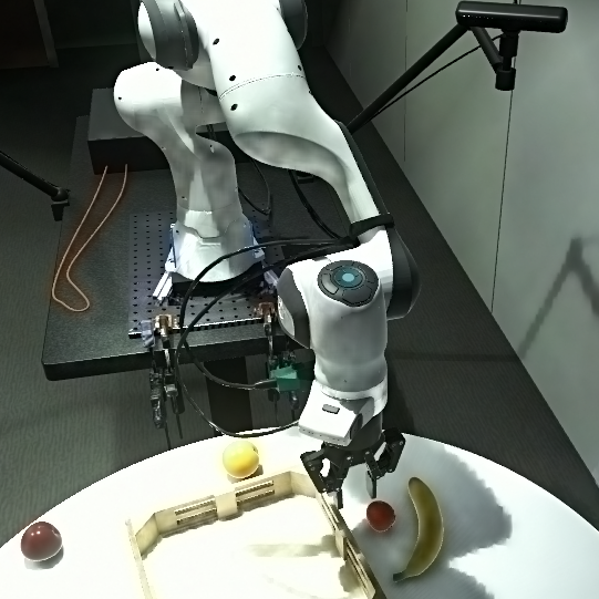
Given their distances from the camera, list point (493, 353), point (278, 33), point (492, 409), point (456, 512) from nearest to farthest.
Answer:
point (278, 33) → point (456, 512) → point (492, 409) → point (493, 353)

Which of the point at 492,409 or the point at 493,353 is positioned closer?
the point at 492,409

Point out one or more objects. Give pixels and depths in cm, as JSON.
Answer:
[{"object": "yellow banana", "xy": [423, 553], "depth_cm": 110.2}, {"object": "wooden tray", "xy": [267, 594], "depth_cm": 109.9}, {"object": "dark red plum", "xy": [42, 544], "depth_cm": 116.0}]

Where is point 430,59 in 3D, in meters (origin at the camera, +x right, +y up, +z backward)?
(0.266, 0.483, -1.664)

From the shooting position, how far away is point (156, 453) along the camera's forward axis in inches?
95.98

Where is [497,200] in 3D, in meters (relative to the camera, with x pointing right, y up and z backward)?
(0.664, 0.330, -2.707)

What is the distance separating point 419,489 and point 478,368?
1.53 m

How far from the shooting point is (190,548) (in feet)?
3.86

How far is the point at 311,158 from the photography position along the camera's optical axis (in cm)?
101.2

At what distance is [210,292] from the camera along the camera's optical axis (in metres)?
1.59

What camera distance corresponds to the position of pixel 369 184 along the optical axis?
3.361 ft

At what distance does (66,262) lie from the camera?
5.677 ft

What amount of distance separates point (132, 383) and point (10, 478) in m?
0.49

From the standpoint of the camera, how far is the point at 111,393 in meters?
2.69

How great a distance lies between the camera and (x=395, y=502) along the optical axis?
1.23m

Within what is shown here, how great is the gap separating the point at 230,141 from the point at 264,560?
1200 mm

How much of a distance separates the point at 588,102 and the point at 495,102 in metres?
0.65
